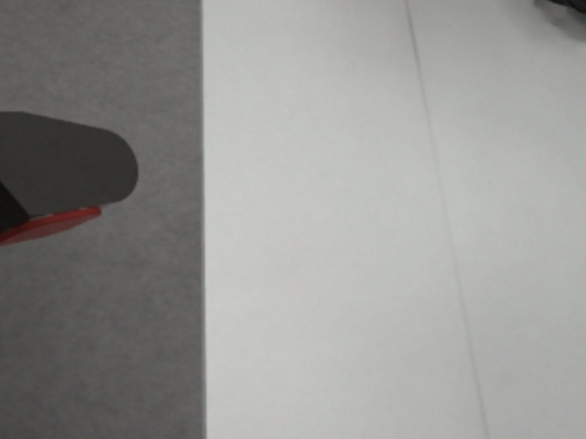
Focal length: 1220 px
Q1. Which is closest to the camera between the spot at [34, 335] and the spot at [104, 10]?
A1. the spot at [34, 335]

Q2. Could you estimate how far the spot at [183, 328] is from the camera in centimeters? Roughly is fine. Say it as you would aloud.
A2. one hundred sixty centimetres

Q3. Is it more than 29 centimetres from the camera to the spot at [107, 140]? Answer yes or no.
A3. yes

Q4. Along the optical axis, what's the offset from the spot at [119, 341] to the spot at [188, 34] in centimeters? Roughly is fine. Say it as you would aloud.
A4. forty-six centimetres

